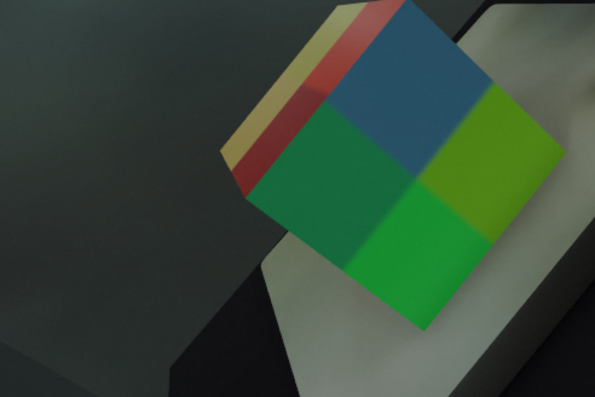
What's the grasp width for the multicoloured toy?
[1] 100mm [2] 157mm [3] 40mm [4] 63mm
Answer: 4
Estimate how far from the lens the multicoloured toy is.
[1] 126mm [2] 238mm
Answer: 1
